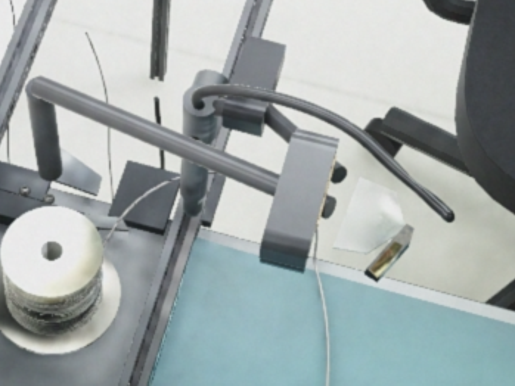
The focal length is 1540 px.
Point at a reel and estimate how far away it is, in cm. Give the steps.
Position in the image: (56, 316)
Edge pixels: (35, 353), (80, 213)
Size in pixels = sqrt((80 - 35)^2 + (353 - 213)^2) = 147 px
Actual size: about 10.8 cm
Distance = focal length * actual size / size in pixels = 1540 * 10.8 / 147 = 113.1 cm
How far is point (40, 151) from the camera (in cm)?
107.7
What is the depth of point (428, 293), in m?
1.145
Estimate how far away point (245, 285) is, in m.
1.141
